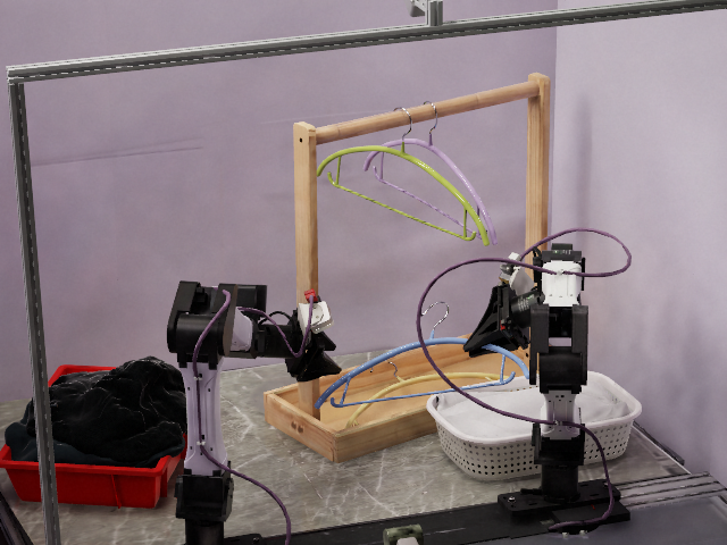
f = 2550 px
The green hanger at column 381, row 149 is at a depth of 4.5 metres.
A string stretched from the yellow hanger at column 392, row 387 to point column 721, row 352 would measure 0.7 metres.
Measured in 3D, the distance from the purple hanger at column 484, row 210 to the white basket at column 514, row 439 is 0.4 metres.
